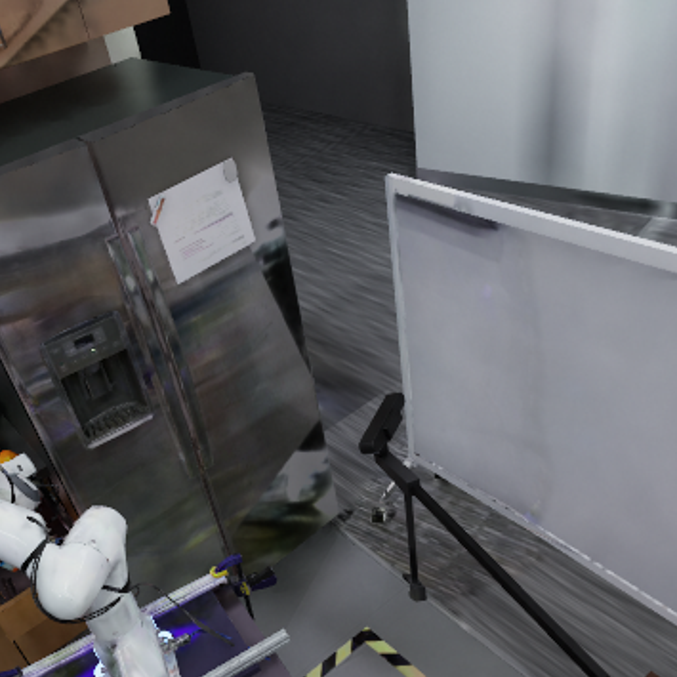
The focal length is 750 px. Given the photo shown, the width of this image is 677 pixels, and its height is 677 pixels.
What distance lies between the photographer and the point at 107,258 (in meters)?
1.94

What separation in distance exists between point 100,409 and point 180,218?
61.5 cm

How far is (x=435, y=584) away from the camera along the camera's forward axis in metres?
2.74

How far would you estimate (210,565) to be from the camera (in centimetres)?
256.5

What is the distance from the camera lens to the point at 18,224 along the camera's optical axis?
177.5cm

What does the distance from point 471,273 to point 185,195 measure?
2.820ft

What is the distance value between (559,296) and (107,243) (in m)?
1.18

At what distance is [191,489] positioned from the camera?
2383mm

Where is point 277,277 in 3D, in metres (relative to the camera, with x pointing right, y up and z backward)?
(-0.196, 0.179, -2.354)

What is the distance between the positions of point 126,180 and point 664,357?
1384 millimetres

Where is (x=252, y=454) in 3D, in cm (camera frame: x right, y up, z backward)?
(-29.7, -40.1, -251.8)

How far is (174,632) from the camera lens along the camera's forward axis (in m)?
1.67

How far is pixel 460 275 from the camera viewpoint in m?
2.33

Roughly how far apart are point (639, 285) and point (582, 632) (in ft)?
4.22

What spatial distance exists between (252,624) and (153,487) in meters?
0.74

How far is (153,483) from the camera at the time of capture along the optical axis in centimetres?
228.7

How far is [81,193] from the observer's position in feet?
6.03

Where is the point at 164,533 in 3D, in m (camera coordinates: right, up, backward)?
(-0.576, -0.644, -2.390)
